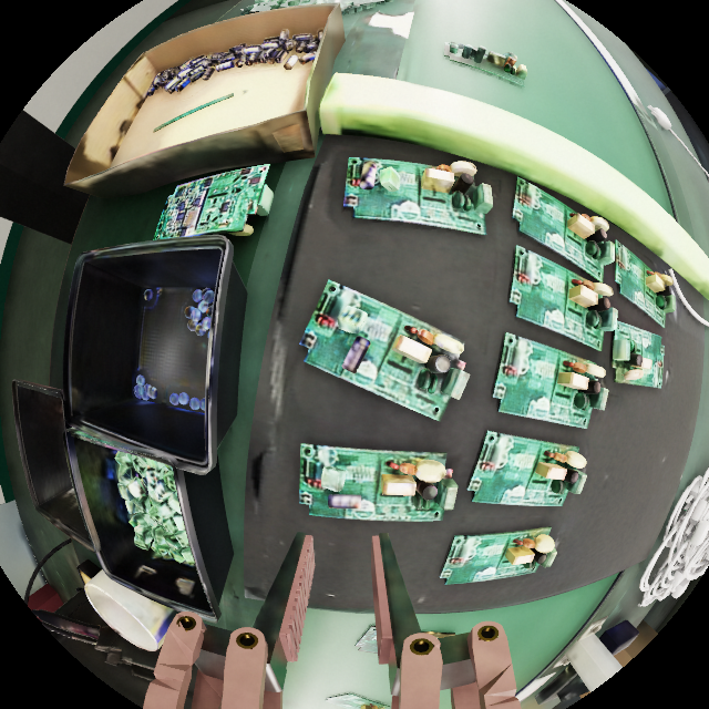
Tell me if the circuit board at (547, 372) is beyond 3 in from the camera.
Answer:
yes
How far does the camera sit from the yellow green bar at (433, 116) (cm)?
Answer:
12.6 cm
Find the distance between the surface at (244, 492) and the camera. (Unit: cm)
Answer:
15.6 cm
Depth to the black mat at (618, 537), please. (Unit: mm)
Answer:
148 mm
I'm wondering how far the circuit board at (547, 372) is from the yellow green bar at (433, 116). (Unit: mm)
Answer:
173 mm
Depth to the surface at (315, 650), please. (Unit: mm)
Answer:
159 mm
